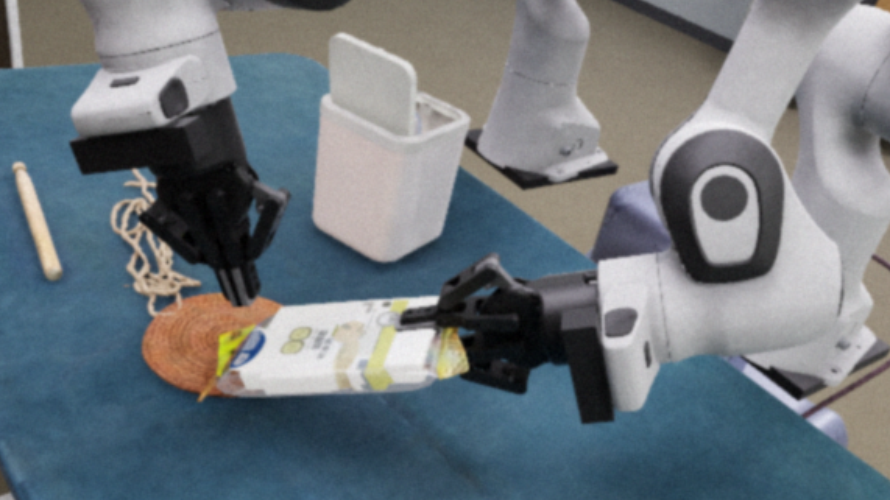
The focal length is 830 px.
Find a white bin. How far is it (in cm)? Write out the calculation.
Pixel: (368, 164)
Endpoints: (319, 136), (456, 171)
Apparent size = √((456 − 319)² + (171 − 136)²) = 141 px
True size ≈ 16.7 cm
Depth = focal length × true size ÷ apparent size = 830 × 16.7 ÷ 141 = 98.3 cm
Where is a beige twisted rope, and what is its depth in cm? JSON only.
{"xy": [173, 287], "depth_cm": 86.9}
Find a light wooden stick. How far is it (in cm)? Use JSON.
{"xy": [44, 251], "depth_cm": 85.0}
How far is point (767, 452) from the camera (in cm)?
84.6
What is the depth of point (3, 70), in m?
1.206
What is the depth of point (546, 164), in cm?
125.2
